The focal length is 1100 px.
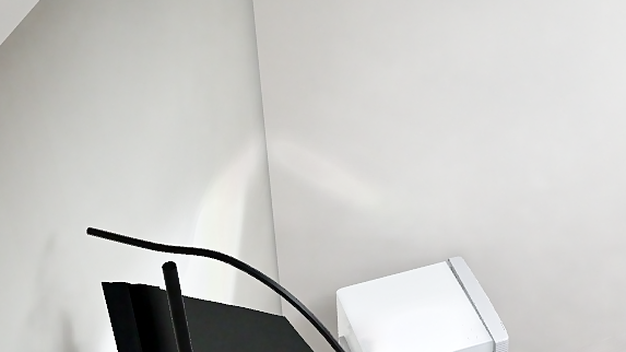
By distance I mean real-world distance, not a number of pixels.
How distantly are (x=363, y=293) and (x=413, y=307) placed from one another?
0.494 ft

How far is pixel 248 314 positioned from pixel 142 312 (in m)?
0.20

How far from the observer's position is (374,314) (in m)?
2.94

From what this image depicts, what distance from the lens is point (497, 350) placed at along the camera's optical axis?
281.5cm

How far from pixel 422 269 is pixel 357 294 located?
20.2 centimetres

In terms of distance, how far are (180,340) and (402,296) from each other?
1.34m

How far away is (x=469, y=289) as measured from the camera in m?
2.97

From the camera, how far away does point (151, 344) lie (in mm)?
1848

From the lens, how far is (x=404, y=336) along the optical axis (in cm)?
285.6

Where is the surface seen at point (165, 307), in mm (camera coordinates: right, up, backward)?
(-237, -211, -1784)

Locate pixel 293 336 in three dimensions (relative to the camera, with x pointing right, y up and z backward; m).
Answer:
(-0.030, -0.247, -1.706)

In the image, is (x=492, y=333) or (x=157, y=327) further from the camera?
(x=492, y=333)

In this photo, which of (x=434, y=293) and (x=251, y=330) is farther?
(x=434, y=293)

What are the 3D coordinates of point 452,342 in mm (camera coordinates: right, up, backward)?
(359, -428, -2819)

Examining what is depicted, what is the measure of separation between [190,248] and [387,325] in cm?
133.1

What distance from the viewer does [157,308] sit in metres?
1.79

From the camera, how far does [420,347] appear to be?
281.8 cm

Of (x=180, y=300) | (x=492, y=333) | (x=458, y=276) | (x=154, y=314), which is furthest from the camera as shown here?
(x=458, y=276)

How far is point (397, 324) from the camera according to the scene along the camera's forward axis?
2.90 m

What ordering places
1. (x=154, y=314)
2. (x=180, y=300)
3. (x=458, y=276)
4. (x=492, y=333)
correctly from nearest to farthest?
(x=180, y=300)
(x=154, y=314)
(x=492, y=333)
(x=458, y=276)

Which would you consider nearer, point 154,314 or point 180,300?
point 180,300

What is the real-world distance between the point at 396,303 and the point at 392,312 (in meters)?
0.04

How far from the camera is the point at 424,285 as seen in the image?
3008mm
